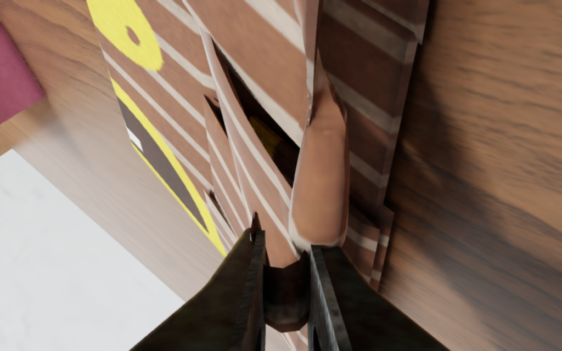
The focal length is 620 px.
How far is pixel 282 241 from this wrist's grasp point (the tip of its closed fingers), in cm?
3.0

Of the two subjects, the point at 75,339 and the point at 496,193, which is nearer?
the point at 496,193

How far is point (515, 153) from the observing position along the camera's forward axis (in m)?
0.14

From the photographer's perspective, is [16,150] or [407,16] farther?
[16,150]

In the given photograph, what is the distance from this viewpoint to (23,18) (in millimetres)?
409

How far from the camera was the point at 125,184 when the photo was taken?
0.49 meters

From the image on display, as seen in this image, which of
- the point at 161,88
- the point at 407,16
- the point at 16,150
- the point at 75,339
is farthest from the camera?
the point at 16,150

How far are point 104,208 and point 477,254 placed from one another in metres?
0.52

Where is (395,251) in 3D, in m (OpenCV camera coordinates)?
(0.039, 0.026, 0.214)

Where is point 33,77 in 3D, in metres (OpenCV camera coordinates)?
(-0.198, -0.079, 0.499)

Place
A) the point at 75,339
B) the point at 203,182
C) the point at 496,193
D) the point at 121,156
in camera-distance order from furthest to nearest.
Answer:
the point at 75,339
the point at 121,156
the point at 203,182
the point at 496,193

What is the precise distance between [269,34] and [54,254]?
2.236 ft

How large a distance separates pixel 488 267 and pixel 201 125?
0.407 ft

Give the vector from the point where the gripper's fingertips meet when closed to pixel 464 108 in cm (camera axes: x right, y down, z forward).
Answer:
(4.1, -3.2, 0.2)

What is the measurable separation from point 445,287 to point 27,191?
0.79 metres

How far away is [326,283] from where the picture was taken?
0.344 feet

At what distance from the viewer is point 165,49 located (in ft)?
0.76

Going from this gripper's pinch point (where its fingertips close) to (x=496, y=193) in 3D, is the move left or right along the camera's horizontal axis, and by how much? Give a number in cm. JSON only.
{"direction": "right", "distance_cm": 5.2}

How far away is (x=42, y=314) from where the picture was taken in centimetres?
67.0

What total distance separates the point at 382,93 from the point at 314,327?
6.4 centimetres

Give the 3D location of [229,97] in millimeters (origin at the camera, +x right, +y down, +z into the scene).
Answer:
(-12, -19, 149)

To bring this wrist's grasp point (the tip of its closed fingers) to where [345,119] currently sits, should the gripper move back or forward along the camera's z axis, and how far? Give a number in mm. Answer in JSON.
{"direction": "back", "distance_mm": 20}

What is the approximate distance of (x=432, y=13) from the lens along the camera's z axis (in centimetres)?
13.4

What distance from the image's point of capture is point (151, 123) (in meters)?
0.30

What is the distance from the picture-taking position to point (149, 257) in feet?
2.04

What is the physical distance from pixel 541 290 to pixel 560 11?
83mm

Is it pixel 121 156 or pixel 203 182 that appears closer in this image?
pixel 203 182
